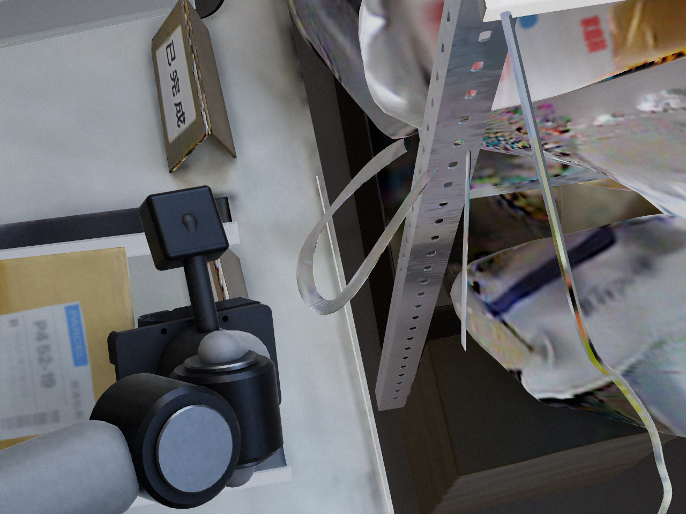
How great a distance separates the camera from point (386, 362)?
203.0 centimetres

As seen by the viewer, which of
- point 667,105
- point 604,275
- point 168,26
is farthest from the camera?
point 604,275

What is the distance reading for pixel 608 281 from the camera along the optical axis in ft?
5.53

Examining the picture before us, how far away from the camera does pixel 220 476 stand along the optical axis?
1089 millimetres

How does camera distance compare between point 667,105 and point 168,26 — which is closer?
point 667,105

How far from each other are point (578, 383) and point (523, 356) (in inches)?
1.93

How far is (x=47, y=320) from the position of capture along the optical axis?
1.29 m

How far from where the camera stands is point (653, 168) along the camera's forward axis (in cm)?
130.3

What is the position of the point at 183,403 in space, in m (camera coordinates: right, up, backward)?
(-0.081, -0.075, -1.077)

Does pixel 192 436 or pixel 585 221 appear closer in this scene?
pixel 192 436

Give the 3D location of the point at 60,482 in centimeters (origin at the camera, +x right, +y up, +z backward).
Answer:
(-13.9, -11.1, -104.2)

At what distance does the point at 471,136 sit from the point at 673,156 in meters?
0.14

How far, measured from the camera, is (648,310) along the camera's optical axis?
1.69 meters

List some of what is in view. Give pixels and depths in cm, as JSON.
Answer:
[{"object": "completed label card", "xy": [181, 63], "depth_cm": 152.0}]

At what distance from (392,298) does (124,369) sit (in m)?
0.59

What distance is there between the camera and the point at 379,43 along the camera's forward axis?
51.66 inches

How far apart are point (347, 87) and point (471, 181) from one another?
10.05 inches

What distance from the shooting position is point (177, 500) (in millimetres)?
1080
